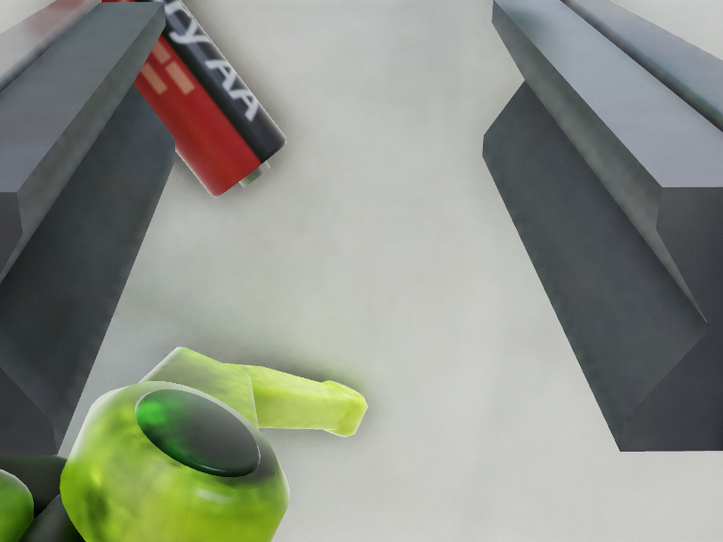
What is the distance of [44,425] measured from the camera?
0.063 m

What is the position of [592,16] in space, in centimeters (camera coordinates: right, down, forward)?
(2.4, -2.6, 9.9)

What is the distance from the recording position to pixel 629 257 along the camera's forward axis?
7.5 cm

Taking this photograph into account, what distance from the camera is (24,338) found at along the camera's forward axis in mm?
66

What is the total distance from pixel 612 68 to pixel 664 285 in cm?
2.3

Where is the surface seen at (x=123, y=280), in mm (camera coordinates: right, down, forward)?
(-22, 1, 87)

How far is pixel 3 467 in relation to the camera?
0.347ft

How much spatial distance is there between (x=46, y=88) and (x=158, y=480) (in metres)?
0.039

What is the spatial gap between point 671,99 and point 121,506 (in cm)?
6.1

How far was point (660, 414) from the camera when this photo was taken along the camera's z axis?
0.212 ft

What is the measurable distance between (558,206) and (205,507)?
0.044 metres

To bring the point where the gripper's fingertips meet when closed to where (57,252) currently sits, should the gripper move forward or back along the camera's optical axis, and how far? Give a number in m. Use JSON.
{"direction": "back", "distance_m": 0.041}

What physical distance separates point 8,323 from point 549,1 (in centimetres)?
7.3

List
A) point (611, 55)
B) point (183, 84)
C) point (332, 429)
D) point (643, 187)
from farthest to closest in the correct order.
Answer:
point (332, 429)
point (183, 84)
point (611, 55)
point (643, 187)

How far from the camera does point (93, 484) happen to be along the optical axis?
93 mm

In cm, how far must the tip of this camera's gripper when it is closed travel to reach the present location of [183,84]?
2.6

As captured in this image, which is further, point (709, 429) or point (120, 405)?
point (120, 405)

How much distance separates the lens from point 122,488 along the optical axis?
0.091m

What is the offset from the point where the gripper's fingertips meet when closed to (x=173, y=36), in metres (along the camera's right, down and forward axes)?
(-0.022, -0.009, 0.015)

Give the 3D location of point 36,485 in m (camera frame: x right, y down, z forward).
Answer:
(-0.036, 0.024, 0.105)

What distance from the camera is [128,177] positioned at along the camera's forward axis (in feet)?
0.321

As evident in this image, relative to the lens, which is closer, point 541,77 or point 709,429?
point 709,429

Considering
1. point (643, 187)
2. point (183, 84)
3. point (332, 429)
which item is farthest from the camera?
point (332, 429)

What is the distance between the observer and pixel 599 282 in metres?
0.077

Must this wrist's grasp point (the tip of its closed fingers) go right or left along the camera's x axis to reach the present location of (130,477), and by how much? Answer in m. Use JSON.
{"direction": "left", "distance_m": 0.018}
